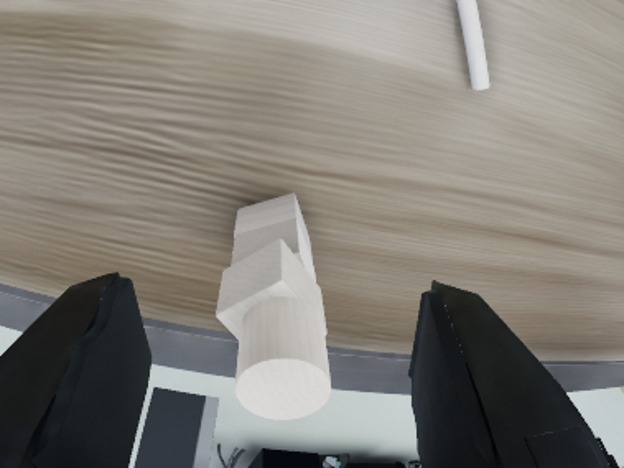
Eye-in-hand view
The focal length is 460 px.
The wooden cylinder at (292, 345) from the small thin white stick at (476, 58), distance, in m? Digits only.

0.154

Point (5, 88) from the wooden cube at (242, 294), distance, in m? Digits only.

0.168

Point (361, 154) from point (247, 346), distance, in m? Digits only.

0.123

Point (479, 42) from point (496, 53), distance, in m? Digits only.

0.018

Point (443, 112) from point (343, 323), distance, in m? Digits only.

0.138

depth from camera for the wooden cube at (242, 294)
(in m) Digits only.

0.157

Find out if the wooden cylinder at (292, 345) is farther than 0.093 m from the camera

Yes

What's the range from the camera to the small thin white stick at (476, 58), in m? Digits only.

0.195

